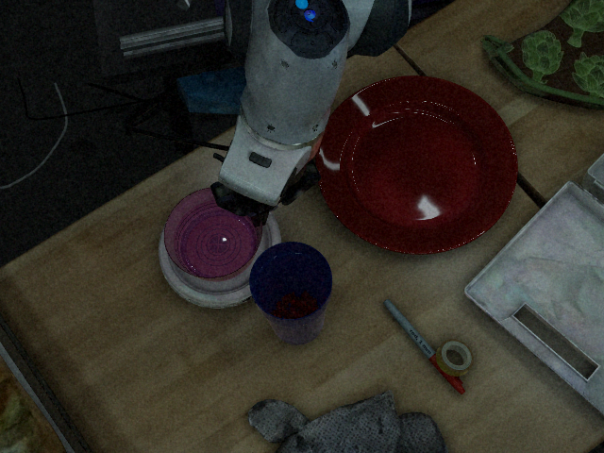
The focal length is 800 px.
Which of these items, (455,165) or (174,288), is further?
(455,165)

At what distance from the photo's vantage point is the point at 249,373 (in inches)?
37.78

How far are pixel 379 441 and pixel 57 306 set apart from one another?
0.43 m

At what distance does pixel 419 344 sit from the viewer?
953mm

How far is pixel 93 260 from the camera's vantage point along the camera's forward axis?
102.7cm

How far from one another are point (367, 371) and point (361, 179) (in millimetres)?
253

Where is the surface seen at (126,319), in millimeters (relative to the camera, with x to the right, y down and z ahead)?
(-218, 116, 994)

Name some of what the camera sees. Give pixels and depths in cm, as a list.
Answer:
- blue cup (277, 265): 90.2 cm
- white paper plates (190, 296): 97.4 cm
- open white plastic box (585, 270): 98.8 cm
- red plate (428, 131): 107.3 cm

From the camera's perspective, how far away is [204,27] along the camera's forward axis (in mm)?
1270

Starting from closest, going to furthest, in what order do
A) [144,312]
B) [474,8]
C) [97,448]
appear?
[97,448] → [144,312] → [474,8]

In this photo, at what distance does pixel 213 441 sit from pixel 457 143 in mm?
493

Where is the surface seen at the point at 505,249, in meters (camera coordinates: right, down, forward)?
(0.249, 0.028, 0.979)

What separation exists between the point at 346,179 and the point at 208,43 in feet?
1.42

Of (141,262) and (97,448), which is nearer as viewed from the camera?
(97,448)

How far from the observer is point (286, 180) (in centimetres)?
76.3

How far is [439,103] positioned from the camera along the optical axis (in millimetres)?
1075

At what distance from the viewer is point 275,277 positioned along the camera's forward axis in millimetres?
924

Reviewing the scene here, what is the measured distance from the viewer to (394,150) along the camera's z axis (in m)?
1.06
